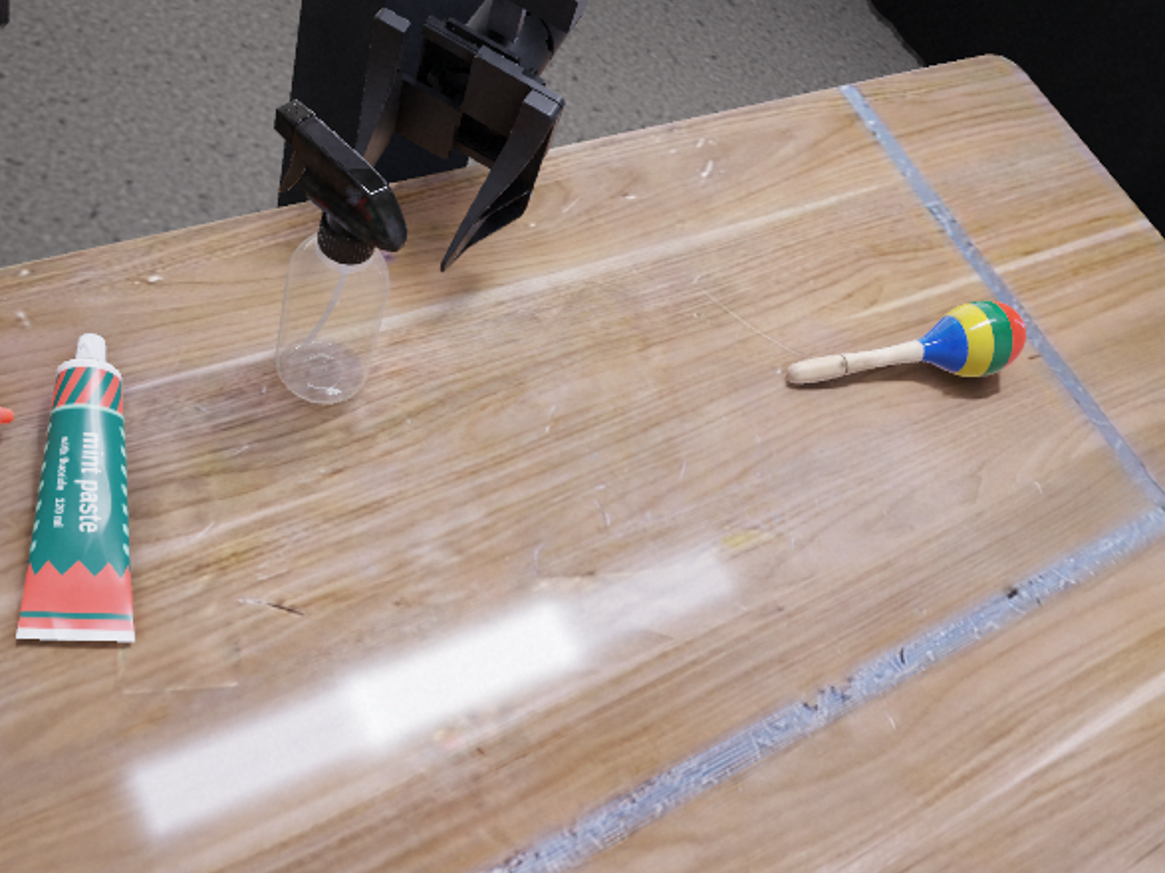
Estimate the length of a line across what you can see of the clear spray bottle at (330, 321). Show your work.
Real size ≈ 5.8 cm
Endpoints: (282, 309), (378, 333)
Size in pixels = √((378 − 282)² + (333 − 309)²) = 99 px
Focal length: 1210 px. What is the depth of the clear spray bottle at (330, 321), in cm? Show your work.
Depth = focal length × real size ÷ size in pixels = 1210 × 5.8 ÷ 99 = 70.9 cm
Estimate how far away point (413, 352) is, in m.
0.81
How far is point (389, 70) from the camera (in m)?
0.74
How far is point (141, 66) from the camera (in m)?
2.02
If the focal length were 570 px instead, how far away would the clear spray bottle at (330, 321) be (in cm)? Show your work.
Depth = focal length × real size ÷ size in pixels = 570 × 5.8 ÷ 99 = 33.4 cm
